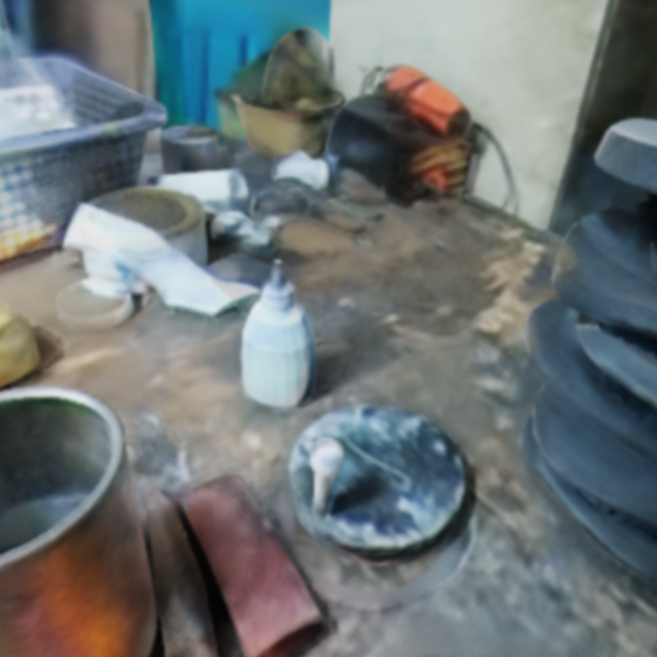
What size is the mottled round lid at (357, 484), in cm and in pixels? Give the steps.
True span ≈ 9.6 cm
Opposite edges: (289, 484), (464, 484)
Span in pixels = 464 - 289 = 175 px
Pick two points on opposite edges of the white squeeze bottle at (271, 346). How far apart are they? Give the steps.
True span ≈ 4.6 cm
Opposite edges: (242, 346), (315, 346)
Span in pixels = 315 - 242 = 73 px
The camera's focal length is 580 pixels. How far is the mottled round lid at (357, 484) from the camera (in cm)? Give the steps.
Distance = focal length · true span / span in pixels = 580 · 9.6 / 175 = 31.8 cm
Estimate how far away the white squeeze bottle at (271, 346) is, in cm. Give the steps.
Distance = focal length · true span / span in pixels = 580 · 4.6 / 73 = 36.5 cm
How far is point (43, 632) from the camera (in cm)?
18.4
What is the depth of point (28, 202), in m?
0.487
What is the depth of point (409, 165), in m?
0.655
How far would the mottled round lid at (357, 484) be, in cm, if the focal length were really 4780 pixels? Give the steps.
Distance = focal length · true span / span in pixels = 4780 · 9.6 / 175 = 262.2 cm
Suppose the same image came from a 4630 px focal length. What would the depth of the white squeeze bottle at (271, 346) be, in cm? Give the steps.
Distance = focal length · true span / span in pixels = 4630 · 4.6 / 73 = 291.8 cm
